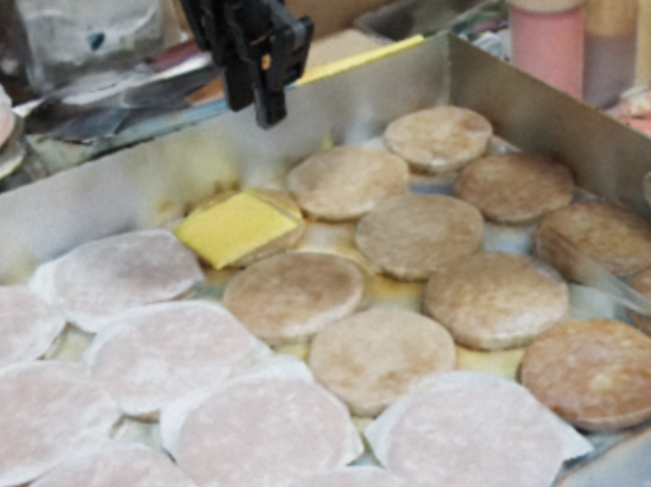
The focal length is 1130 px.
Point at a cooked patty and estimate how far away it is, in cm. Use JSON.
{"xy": [601, 360], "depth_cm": 73.4}
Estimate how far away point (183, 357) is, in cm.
76.7
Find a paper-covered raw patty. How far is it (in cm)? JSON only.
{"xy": [497, 434], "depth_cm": 68.9}
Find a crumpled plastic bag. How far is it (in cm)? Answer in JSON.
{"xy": [89, 22], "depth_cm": 104.9}
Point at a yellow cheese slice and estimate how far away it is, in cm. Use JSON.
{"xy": [243, 212], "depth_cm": 90.6}
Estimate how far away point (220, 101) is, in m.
1.00
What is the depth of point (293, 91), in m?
0.95
